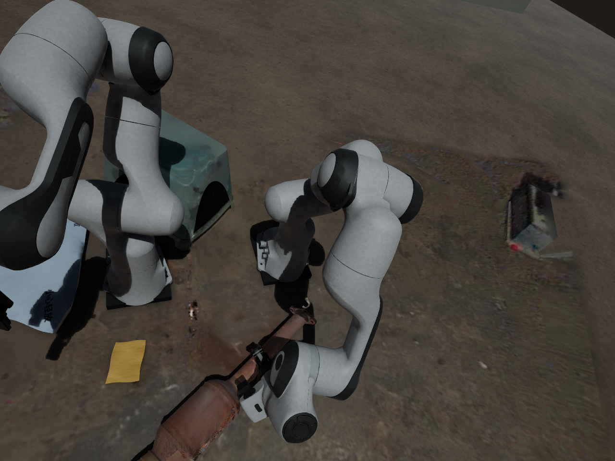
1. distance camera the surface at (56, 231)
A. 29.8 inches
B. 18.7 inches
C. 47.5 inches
B.
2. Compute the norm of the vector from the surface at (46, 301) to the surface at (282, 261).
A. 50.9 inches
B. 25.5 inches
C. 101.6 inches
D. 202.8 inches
B.
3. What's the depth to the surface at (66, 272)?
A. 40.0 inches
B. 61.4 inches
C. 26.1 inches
A.
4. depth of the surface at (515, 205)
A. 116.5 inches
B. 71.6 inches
B.
